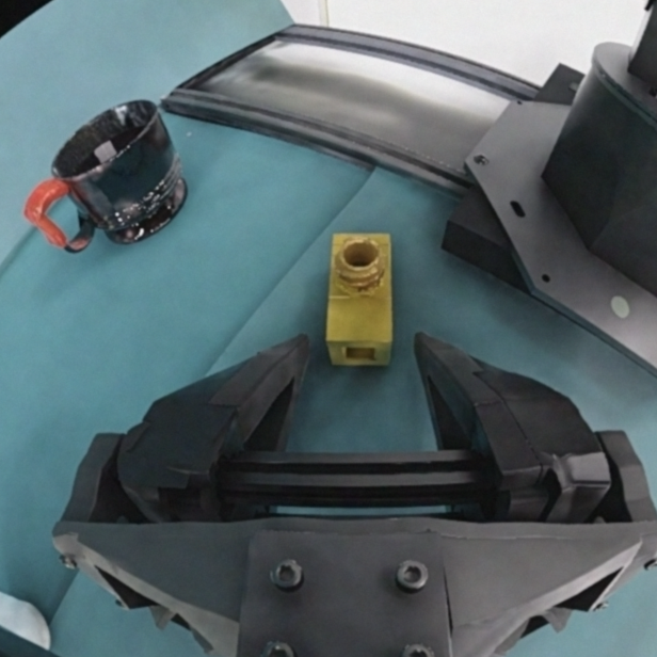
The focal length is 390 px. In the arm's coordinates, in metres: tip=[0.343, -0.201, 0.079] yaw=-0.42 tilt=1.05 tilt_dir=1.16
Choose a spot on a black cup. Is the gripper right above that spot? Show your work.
Black cup: pixel (134, 186)
Where the gripper would land: (362, 348)
Error right in the image ≈ -0.124 m
Error up in the image ≈ 0.086 m
Image right, in the arm's axes = (cos(yaw), sin(yaw)) = (cos(-0.42), sin(-0.42)) = (0.913, -0.408)
Image up, in the arm's axes = (-sin(yaw), cos(yaw)) = (0.408, 0.913)
Move = error right × image right + error up × image up = -0.124 × (0.913, -0.408) + 0.086 × (0.408, 0.913) = (-0.078, 0.129) m
New position = tip + move = (0.343, -0.201) + (-0.078, 0.129) = (0.265, -0.072) m
Distance to move = √((-0.078)² + 0.129²) = 0.151 m
Lined up (within 0.02 m)? 0.151 ≥ 0.02, so no
